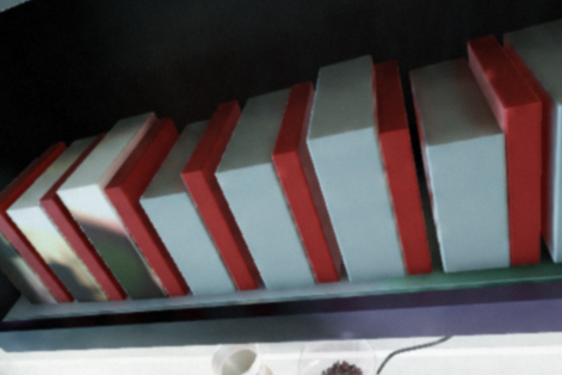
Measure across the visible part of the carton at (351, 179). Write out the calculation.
Actual size ≈ 22.5 cm
Opposite edges: (333, 64), (368, 279)
Apparent size = √((368 − 333)² + (279 − 64)²) = 218 px
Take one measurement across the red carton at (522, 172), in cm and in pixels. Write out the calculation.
Actual size ≈ 20.0 cm
Opposite edges: (495, 38), (540, 255)
Apparent size = √((540 − 495)² + (255 − 38)²) = 222 px
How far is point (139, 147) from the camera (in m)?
0.51
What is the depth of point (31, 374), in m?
1.40
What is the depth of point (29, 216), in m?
0.50
